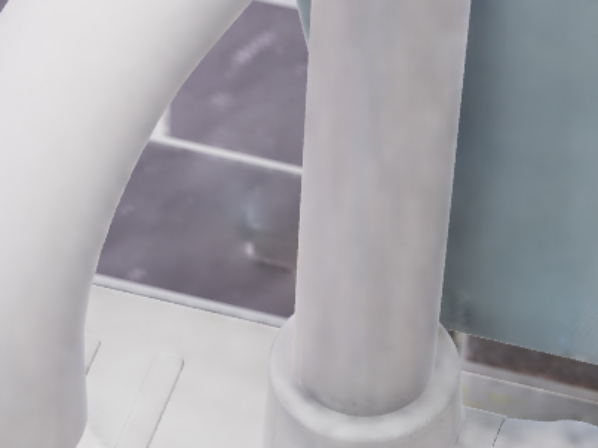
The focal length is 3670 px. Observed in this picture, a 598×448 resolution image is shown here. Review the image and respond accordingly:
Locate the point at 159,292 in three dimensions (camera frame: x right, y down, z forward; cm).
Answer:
(-2.9, 1.4, 76.6)

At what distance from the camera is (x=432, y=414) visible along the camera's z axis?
65.3cm

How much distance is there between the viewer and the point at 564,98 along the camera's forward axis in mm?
632

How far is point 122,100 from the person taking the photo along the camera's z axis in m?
0.48

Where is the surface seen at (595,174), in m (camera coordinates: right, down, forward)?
(0.052, -0.009, 0.647)

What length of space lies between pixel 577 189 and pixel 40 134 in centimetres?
19.3

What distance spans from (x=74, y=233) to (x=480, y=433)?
19.9cm

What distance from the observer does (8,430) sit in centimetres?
49.8

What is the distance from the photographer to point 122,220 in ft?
2.47

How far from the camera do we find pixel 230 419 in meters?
0.75

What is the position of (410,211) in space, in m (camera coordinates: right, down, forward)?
(0.019, -0.002, 0.611)

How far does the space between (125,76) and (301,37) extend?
217mm

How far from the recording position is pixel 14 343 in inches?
19.17

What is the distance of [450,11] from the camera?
1.899ft

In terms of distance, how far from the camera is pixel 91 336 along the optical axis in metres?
0.76
